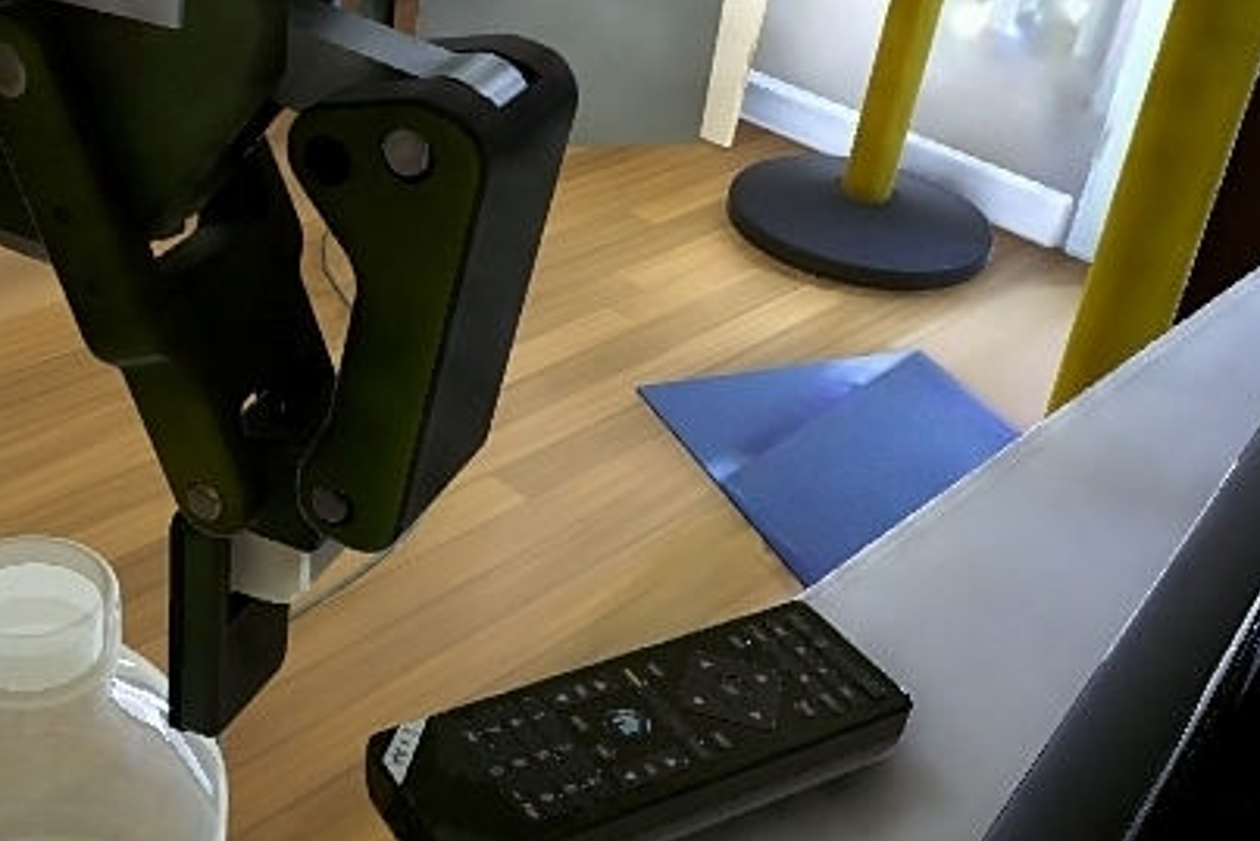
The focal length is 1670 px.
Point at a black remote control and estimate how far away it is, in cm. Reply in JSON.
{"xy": [589, 730], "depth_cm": 47.7}
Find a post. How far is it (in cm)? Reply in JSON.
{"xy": [1120, 301], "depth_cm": 121.2}
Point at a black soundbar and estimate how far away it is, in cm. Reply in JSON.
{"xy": [1252, 692], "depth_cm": 42.4}
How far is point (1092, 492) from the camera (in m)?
0.65
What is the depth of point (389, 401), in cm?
18.7
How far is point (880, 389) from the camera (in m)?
1.93
